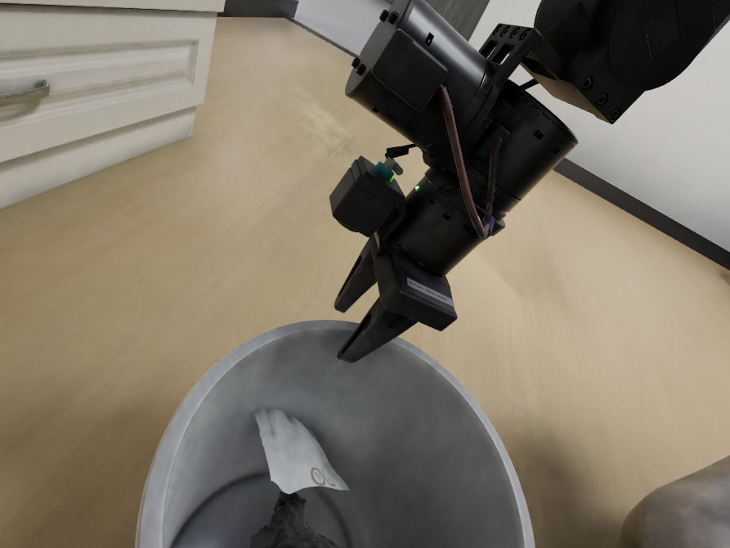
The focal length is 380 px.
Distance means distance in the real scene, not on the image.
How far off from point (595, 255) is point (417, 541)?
1391mm

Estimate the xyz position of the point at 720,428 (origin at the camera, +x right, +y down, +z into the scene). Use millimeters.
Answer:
(851, 370, 873)

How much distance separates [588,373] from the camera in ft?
2.678

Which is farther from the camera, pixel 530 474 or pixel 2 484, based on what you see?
pixel 530 474

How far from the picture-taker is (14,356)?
1.374 ft

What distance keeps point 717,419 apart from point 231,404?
1173 millimetres

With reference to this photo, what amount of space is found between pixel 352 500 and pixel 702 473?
1.162 ft

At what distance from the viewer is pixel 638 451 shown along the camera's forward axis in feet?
2.292

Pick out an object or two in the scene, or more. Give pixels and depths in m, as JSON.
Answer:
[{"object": "white wrapper", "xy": [305, 454], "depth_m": 0.332}]

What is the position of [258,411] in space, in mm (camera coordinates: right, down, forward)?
(-87, 113, 322)

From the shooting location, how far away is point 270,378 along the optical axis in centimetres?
29.7

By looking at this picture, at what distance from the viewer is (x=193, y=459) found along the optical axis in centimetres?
26.6

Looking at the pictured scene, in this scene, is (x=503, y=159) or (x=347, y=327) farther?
(x=347, y=327)

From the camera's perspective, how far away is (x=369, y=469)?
38.0 cm

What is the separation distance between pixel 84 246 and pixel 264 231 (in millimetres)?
270

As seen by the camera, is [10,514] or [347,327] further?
[10,514]

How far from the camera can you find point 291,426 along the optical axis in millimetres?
350

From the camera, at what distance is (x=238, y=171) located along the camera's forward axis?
2.725ft
